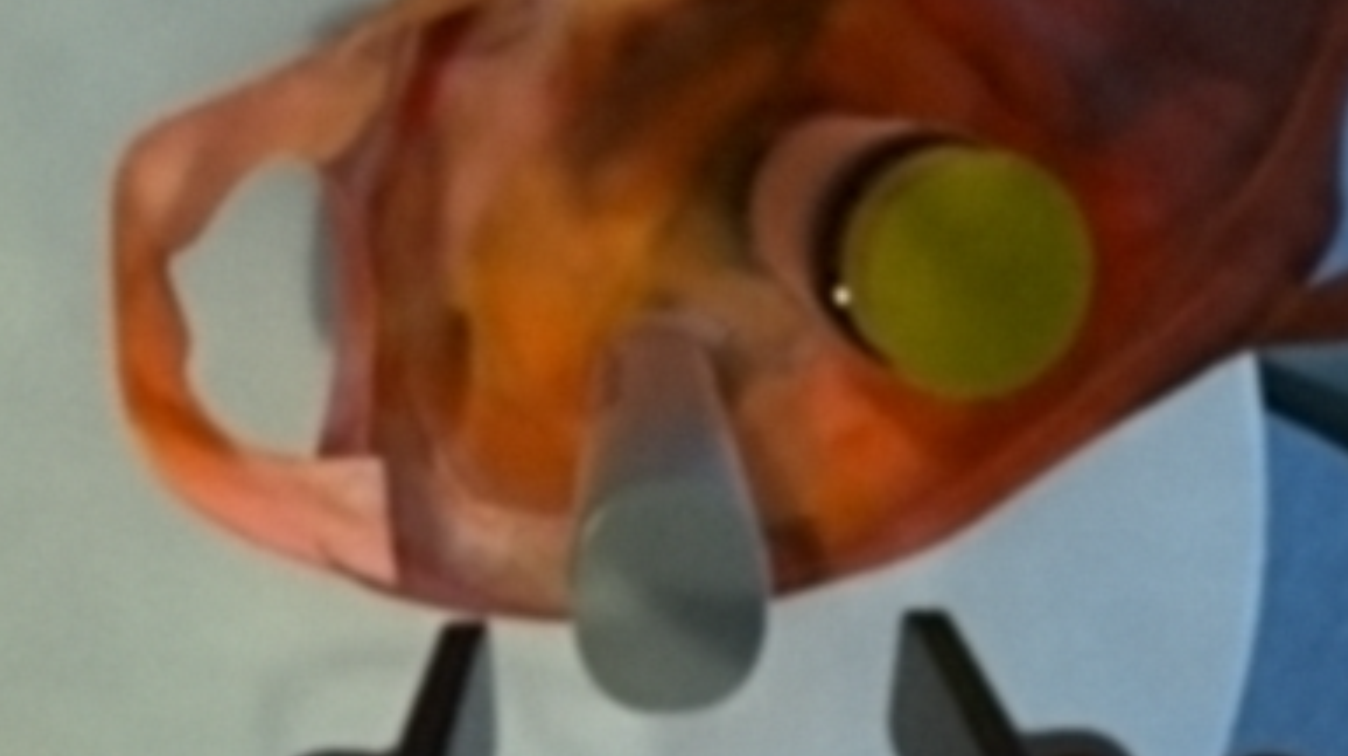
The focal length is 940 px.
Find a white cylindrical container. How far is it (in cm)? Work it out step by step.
Position in the image: (670, 383)
Edges: (588, 407), (717, 396)
Size in pixels = √((717 - 588)² + (407 - 396)²) = 129 px
True size ≈ 2.6 cm
Depth = focal length · true size / size in pixels = 940 · 2.6 / 129 = 18.9 cm
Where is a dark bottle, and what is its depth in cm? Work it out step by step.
Position in the image: (828, 183)
Edges: (808, 310), (892, 122)
Size in pixels = √((892 - 808)² + (310 - 122)²) = 206 px
True size ≈ 3.9 cm
Depth = focal length · true size / size in pixels = 940 · 3.9 / 206 = 17.8 cm
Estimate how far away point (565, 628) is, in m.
0.269
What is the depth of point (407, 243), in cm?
24.6
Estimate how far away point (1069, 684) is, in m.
0.278
